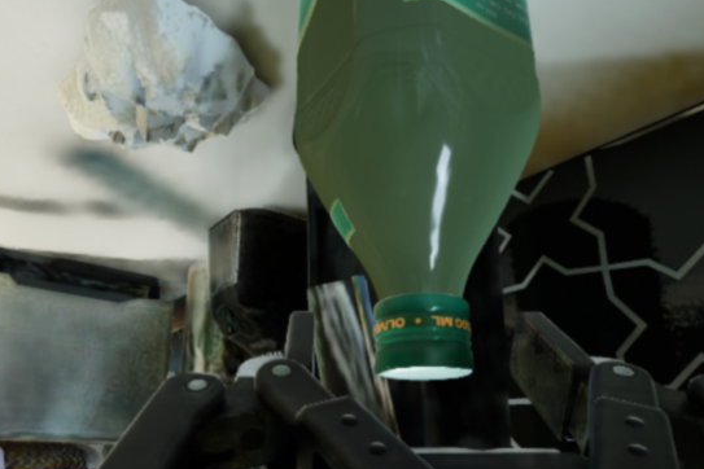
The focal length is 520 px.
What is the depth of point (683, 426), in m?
0.112
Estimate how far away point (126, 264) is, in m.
0.782
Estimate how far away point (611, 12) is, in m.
0.322
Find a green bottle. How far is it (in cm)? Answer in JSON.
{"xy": [403, 82], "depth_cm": 15.3}
